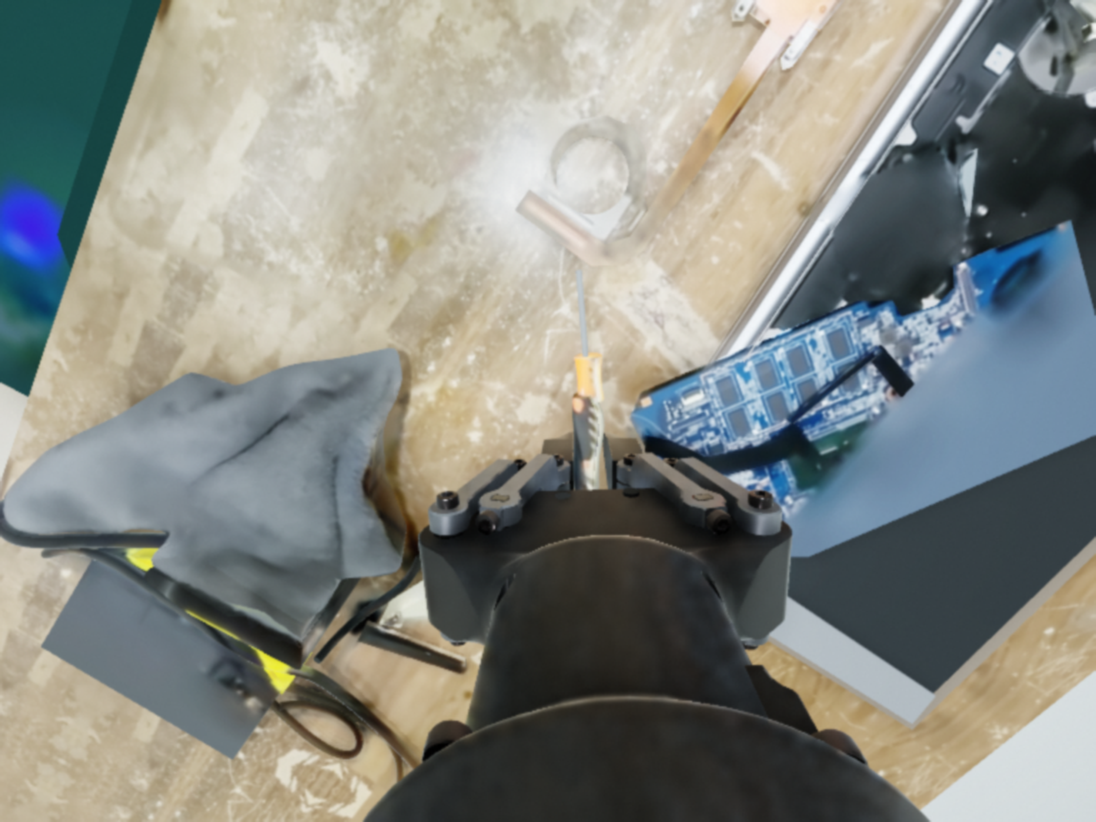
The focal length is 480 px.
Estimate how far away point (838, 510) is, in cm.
24.3
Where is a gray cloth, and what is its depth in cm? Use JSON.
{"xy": [250, 558], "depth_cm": 20.8}
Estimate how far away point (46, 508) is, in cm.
26.2
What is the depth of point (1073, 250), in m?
0.209
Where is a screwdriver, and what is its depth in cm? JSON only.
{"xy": [590, 437], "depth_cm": 22.2}
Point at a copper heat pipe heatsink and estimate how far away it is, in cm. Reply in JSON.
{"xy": [784, 20], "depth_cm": 20.2}
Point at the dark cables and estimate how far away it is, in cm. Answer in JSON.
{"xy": [353, 711], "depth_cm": 30.0}
